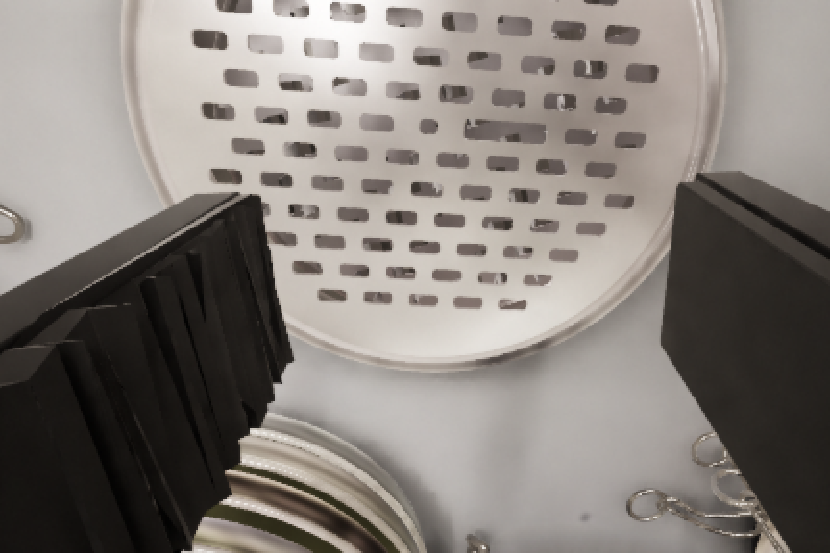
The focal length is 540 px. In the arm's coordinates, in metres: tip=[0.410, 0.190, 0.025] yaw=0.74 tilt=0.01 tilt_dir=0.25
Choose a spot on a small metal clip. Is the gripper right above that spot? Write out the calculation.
Small metal clip: at (2, 240)
Where the gripper would land: (470, 185)
Offset right in the image: about -0.137 m
Offset up in the image: about -0.016 m
Image right, in the arm's axes = (cos(yaw), sin(yaw)) = (cos(0.74), sin(0.74)) = (0.738, 0.674)
Image up, in the arm's axes = (-sin(yaw), cos(yaw)) = (-0.674, 0.738)
Move = offset right * image right + offset up * image up = -0.137 * (0.738, 0.674) + (-0.016) * (-0.674, 0.738) = (-0.090, -0.104) m
Target = tip + move = (0.410, 0.190) + (-0.090, -0.104) = (0.320, 0.086) m
Distance to move = sqrt((-0.090)^2 + (-0.104)^2) = 0.138 m
Lined up (within 0.02 m)? 0.138 >= 0.02, so no
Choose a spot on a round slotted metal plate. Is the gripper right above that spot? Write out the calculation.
Round slotted metal plate: at (175, 121)
Where the gripper would land: (470, 185)
Offset right in the image: about -0.068 m
Offset up in the image: about 0.017 m
Image right, in the arm's axes = (cos(yaw), sin(yaw)) = (cos(0.74), sin(0.74)) = (0.738, 0.674)
Image up, in the arm's axes = (-sin(yaw), cos(yaw)) = (-0.674, 0.738)
Move = offset right * image right + offset up * image up = -0.068 * (0.738, 0.674) + 0.017 * (-0.674, 0.738) = (-0.062, -0.033) m
Target = tip + move = (0.410, 0.190) + (-0.062, -0.033) = (0.348, 0.157) m
Distance to move = sqrt((-0.062)^2 + (-0.033)^2) = 0.070 m
Lined up (within 0.02 m)? 0.070 >= 0.02, so no
